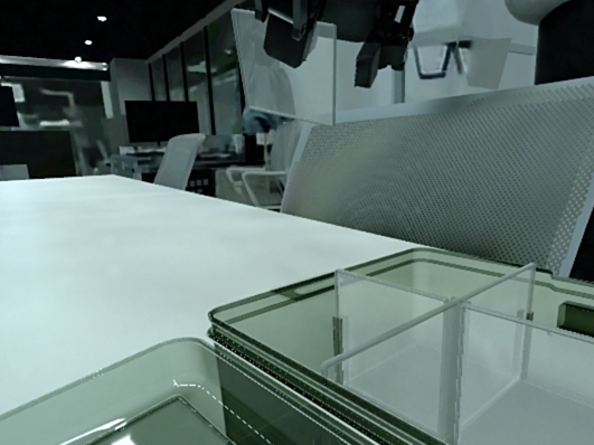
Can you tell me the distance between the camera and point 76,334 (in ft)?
0.78

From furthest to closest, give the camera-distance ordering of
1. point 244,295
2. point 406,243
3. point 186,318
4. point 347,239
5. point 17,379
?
point 347,239
point 406,243
point 244,295
point 186,318
point 17,379

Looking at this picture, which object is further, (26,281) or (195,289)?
(26,281)

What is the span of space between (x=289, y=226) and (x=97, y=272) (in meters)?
0.23

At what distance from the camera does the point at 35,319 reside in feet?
0.86

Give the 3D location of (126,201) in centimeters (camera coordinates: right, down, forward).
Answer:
(-32.4, -3.7, 85.1)

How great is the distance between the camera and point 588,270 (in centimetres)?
44.7

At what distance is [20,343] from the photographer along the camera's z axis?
229 millimetres

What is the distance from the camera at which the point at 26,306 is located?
28.5 cm

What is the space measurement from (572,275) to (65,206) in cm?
81.7

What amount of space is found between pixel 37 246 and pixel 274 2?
1.383 feet

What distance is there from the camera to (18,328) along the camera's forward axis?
0.822 feet

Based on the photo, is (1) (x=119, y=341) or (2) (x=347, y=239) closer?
(1) (x=119, y=341)

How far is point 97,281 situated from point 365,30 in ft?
0.86

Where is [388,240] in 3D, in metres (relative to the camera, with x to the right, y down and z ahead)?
(0.092, 0.019, 0.424)

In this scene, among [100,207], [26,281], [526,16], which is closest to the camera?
[26,281]

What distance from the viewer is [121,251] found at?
1.421 ft

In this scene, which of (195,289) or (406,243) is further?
(406,243)

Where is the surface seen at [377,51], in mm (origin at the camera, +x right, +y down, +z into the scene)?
(43, -89, 229)

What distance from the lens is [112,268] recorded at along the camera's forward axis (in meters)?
0.37

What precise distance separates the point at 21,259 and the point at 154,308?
0.725ft

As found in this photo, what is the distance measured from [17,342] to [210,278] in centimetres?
12.7

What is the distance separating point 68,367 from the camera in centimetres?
20.0
